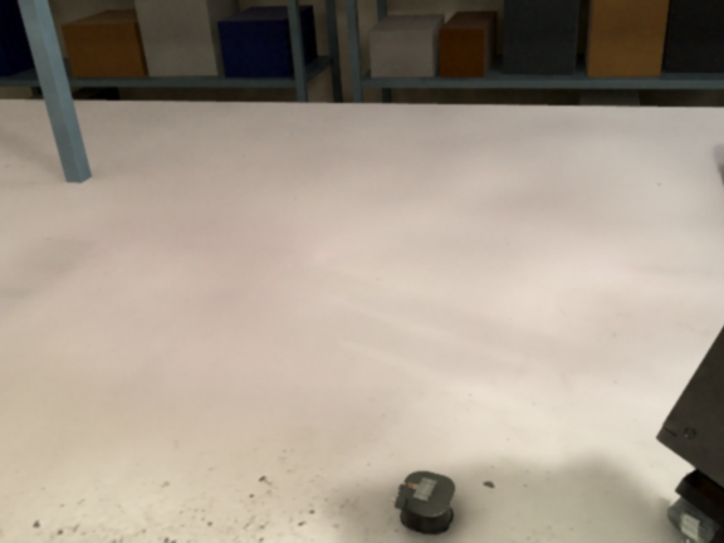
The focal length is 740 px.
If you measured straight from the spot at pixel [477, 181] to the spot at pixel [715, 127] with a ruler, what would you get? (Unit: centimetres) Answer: 39.8 cm.
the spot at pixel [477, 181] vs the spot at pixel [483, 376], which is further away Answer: The spot at pixel [477, 181].
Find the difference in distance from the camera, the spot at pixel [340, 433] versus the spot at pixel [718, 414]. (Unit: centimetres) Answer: 25.0 cm.
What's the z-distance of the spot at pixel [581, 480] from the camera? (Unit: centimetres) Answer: 46.5 cm.
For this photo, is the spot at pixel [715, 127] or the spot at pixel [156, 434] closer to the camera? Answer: The spot at pixel [156, 434].
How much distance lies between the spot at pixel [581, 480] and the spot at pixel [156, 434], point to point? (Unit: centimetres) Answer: 29.5 cm.
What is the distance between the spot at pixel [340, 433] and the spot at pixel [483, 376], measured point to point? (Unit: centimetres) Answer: 12.3 cm.
